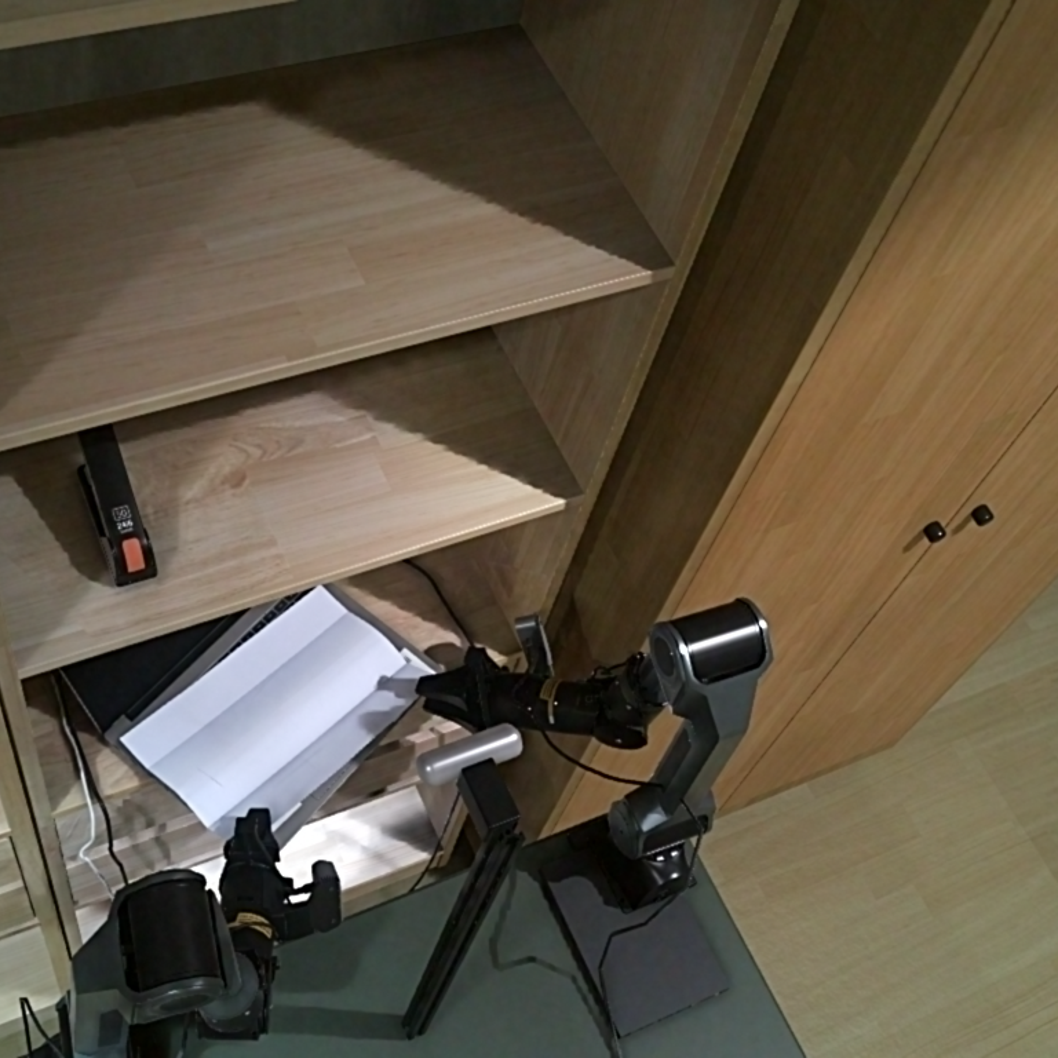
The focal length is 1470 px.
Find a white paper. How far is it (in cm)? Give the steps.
Pixel: (335, 689)
Opposite edges: (179, 795), (381, 633)
Apparent size = sqrt((381 - 179)^2 + (795 - 633)^2) = 259 px
Real size ≈ 29.4 cm
Depth = focal length * real size / apparent size = 1470 * 29.4 / 259 = 166.9 cm
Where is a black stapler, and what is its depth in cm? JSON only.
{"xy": [126, 542], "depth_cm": 131.2}
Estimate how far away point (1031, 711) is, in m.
2.757
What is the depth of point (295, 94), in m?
1.227
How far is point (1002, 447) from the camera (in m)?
1.574
